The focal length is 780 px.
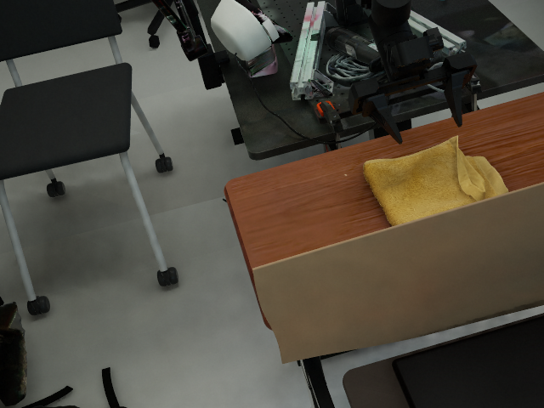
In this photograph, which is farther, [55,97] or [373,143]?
[55,97]

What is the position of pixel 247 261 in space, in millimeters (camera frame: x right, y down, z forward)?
(-35, 83, 1130)

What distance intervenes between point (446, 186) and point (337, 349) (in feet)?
0.947

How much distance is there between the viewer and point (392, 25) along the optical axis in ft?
3.677

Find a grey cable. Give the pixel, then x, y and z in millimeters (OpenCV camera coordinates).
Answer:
(331, 67), at (116, -267, 1527)

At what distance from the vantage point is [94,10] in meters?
2.272

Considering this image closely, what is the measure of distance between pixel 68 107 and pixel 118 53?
0.277 metres

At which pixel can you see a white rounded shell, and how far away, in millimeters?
[258, 32], 1496 millimeters

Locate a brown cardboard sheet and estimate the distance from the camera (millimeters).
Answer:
[354,303], 1010 millimeters

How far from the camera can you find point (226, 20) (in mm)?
1536

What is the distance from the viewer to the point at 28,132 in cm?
211.8

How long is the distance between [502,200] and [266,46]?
29.06 inches

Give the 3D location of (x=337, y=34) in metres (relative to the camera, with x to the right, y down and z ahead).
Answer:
(0.133, -0.341, 1.572)

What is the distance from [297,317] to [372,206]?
0.243m

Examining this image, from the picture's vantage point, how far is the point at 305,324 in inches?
40.64

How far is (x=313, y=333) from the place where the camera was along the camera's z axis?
1055 millimetres

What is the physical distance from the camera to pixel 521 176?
1.166 meters

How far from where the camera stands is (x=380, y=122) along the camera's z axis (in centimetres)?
114.9

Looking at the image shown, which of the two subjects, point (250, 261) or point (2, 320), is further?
point (2, 320)

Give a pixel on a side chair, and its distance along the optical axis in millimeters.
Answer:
(70, 105), 2187 millimeters

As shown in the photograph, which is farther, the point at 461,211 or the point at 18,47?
the point at 18,47
